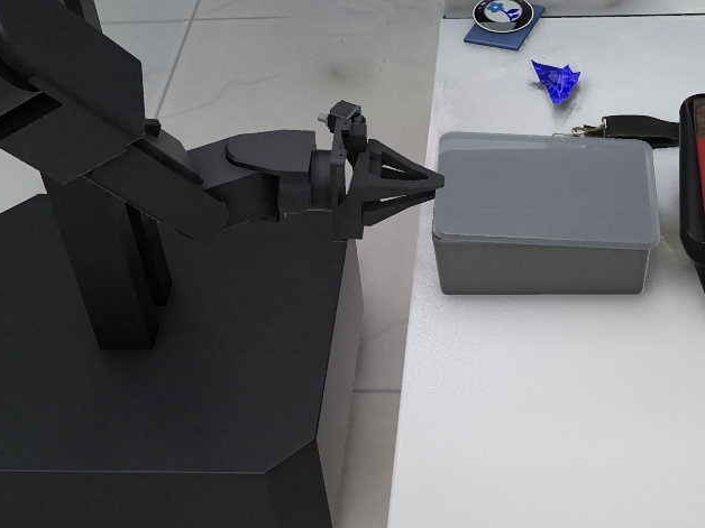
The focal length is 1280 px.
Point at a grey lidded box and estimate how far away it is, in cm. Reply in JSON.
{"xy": [510, 182], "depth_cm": 118.2}
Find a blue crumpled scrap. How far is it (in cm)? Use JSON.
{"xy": [559, 77], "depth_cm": 145.1}
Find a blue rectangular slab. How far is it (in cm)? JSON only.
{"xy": [490, 39], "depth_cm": 151.8}
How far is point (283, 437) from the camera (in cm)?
172.8
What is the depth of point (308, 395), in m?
1.78
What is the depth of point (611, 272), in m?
1.17
